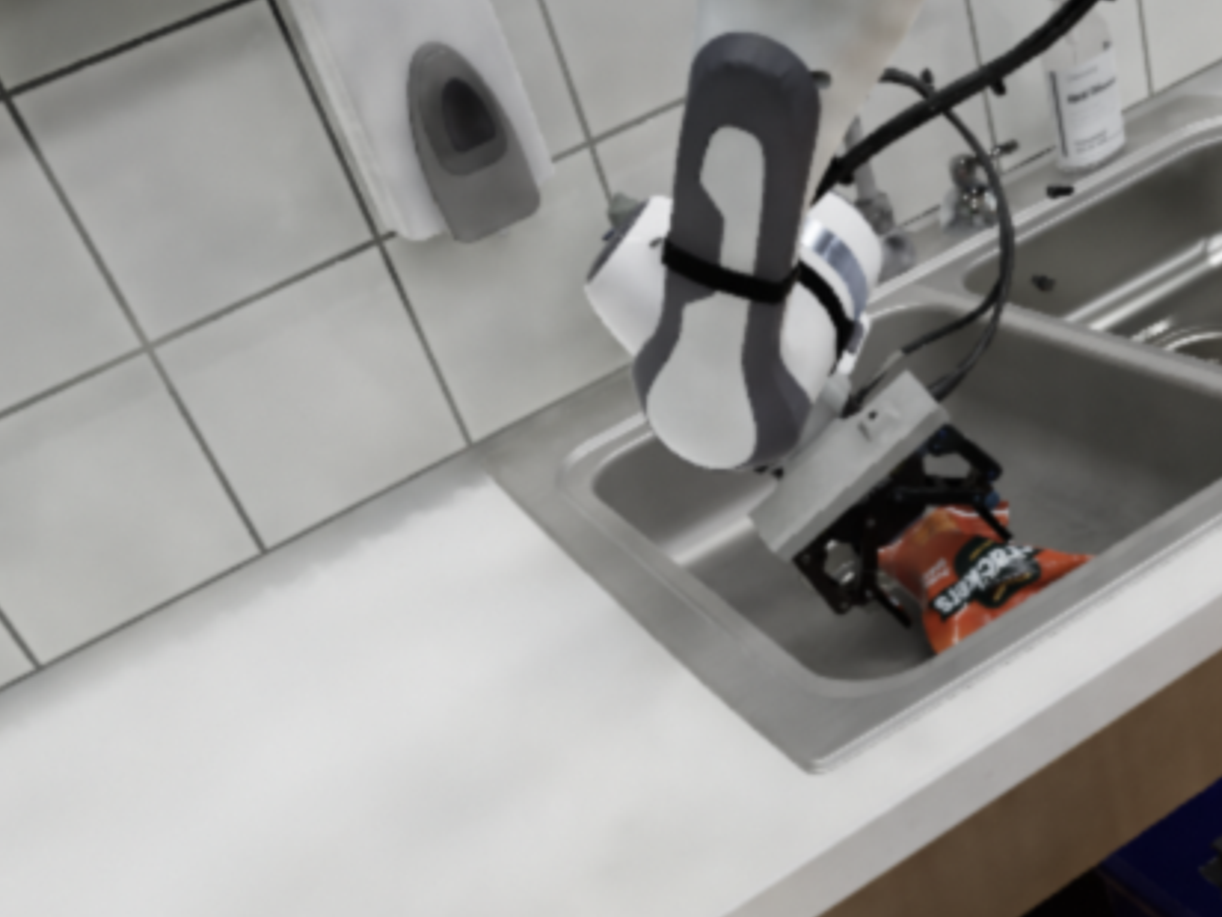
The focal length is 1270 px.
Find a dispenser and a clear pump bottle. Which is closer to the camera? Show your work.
Dispenser: at (484, 140), depth ≈ 95.0 cm
Clear pump bottle: at (1078, 69), depth ≈ 117.3 cm
Comparison: 95.0 < 117.3
Closer to the camera: dispenser
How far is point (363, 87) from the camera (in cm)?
92.2
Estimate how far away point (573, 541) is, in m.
0.938
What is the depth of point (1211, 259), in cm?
124.6
